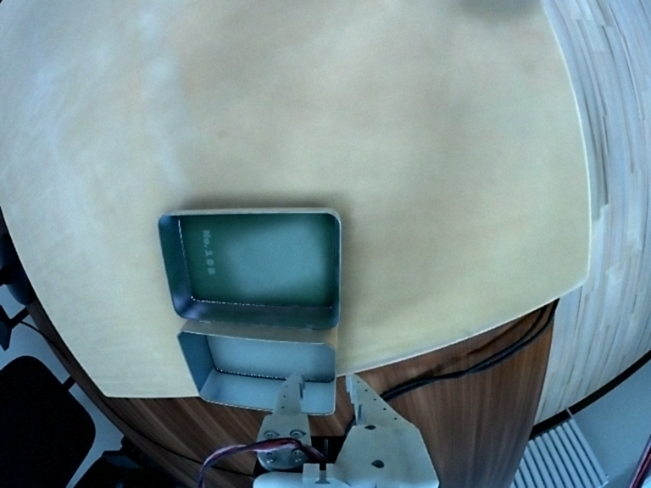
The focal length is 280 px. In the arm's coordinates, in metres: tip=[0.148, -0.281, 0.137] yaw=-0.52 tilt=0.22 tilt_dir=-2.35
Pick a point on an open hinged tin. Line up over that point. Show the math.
Open hinged tin: at (291, 290)
Going straight down, the gripper lands at: (324, 338)
Offset right in the picture ≈ -0.022 m
Offset up in the picture ≈ 0.042 m
Picture right, in the arm's axes = (cos(yaw), sin(yaw)) = (cos(-0.52), sin(-0.52)) = (0.868, -0.497)
Picture up, in the arm's axes = (-sin(yaw), cos(yaw)) = (0.497, 0.868)
Move = offset right × picture right + offset up × picture up = -0.022 × (0.868, -0.497) + 0.042 × (0.497, 0.868) = (0.002, 0.047) m
Goal = tip + move = (0.148, -0.281) + (0.002, 0.047) = (0.150, -0.234) m
Distance to move = √(0.002² + 0.047²) = 0.047 m
Already lined up (within 0.02 m)? 0.047 ≥ 0.02, so no
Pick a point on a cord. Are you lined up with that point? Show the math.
Cord: at (486, 361)
Going straight down, the gripper lands at: (324, 338)
Offset right in the picture ≈ 0.144 m
Offset up in the picture ≈ -0.035 m
Picture right, in the arm's axes = (cos(yaw), sin(yaw)) = (cos(-0.52), sin(-0.52)) = (0.868, -0.497)
Picture up, in the arm's axes = (-sin(yaw), cos(yaw)) = (0.497, 0.868)
Move = offset right × picture right + offset up × picture up = 0.144 × (0.868, -0.497) + (-0.035) × (0.497, 0.868) = (0.108, -0.102) m
Goal = tip + move = (0.148, -0.281) + (0.108, -0.102) = (0.256, -0.383) m
Distance to move = √(0.108² + (-0.102)²) = 0.149 m
Lined up (within 0.02 m)? 0.149 ≥ 0.02, so no
